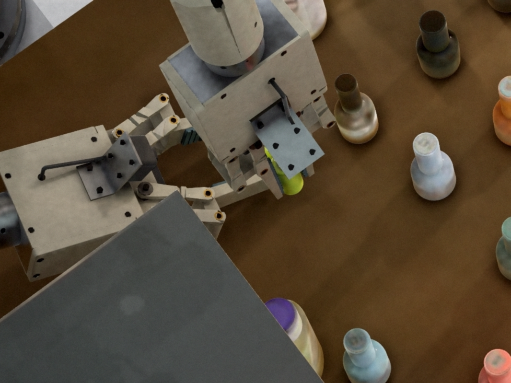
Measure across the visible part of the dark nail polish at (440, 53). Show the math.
True size ≈ 2.9 cm
Endpoints: (418, 58), (459, 49)
Size in the image = √((459 − 418)² + (58 − 49)²) = 42 px
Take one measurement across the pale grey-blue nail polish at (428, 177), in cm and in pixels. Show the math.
True size ≈ 2.9 cm
Endpoints: (412, 182), (454, 171)
Size in the image = √((454 − 412)² + (182 − 171)²) = 43 px
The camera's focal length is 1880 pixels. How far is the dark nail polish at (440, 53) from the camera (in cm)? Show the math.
Depth = focal length × true size / size in the image = 1880 × 2.9 / 42 = 129.8 cm
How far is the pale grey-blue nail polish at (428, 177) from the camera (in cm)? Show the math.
Depth = focal length × true size / size in the image = 1880 × 2.9 / 43 = 126.8 cm
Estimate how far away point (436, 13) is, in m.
1.289
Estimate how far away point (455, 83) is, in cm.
133.6
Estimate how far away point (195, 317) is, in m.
0.984
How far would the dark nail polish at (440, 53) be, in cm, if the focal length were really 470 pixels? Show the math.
Depth = focal length × true size / size in the image = 470 × 2.9 / 42 = 32.5 cm
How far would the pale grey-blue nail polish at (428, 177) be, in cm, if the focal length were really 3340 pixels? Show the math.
Depth = focal length × true size / size in the image = 3340 × 2.9 / 43 = 225.3 cm
